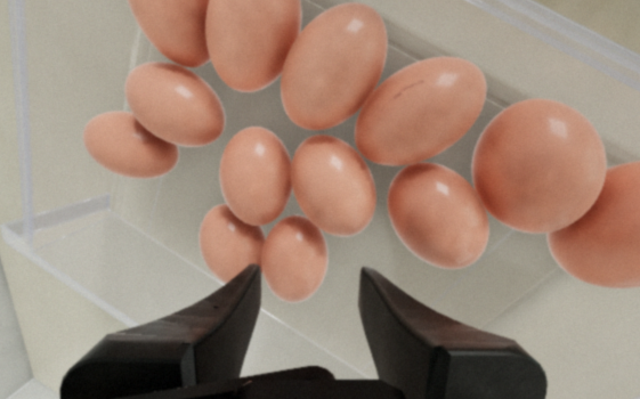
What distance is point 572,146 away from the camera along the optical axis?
8.8cm

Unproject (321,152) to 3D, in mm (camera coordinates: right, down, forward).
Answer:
(0, -23, 114)

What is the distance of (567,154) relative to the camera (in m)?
0.09

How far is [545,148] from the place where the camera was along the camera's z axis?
0.09 m

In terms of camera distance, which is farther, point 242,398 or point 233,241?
point 233,241

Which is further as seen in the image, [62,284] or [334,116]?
[62,284]

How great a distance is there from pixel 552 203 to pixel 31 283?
564mm

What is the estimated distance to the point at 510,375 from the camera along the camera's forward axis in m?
0.05

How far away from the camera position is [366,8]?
3.70 inches

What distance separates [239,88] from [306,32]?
43mm

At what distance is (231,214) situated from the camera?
0.15 meters

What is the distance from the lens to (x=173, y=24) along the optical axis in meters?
0.10

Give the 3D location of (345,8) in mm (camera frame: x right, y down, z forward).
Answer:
(9, -76, 93)

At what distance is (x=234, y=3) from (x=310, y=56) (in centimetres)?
3.8

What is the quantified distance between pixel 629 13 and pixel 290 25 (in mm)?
141

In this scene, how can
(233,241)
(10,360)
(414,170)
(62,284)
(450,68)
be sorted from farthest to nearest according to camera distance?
(10,360)
(62,284)
(233,241)
(414,170)
(450,68)

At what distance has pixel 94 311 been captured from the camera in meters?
0.31
